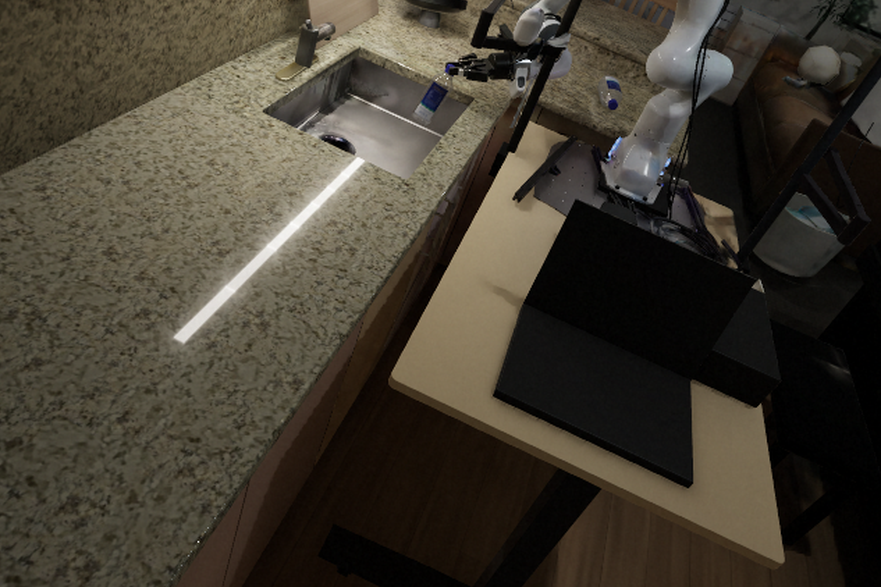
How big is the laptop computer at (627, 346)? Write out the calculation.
Actual span ≈ 39.8 cm
Edges: (586, 440), (674, 243)
Span in pixels = √((674 - 586)² + (440 - 243)²) = 216 px
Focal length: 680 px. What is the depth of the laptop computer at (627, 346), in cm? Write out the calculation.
Depth = focal length · actual span / span in pixels = 680 · 39.8 / 216 = 125.3 cm
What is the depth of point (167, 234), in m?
1.156
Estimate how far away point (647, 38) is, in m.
2.611
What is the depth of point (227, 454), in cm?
87.9
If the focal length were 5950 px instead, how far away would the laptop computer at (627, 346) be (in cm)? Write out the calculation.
Depth = focal length · actual span / span in pixels = 5950 · 39.8 / 216 = 1096.3 cm
